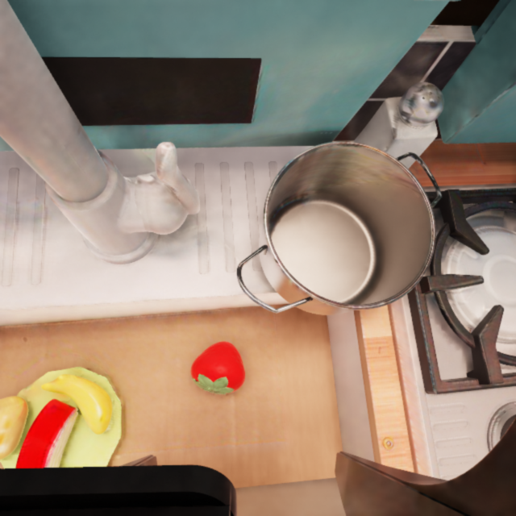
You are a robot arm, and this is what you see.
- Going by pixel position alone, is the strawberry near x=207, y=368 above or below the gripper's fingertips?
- Above.
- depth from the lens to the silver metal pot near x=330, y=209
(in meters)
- Approximately 0.259 m.
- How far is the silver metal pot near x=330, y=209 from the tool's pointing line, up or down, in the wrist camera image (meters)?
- Up 0.073 m.
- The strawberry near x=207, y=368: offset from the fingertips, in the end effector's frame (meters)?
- Left 0.031 m / down 0.046 m / forward 0.122 m.
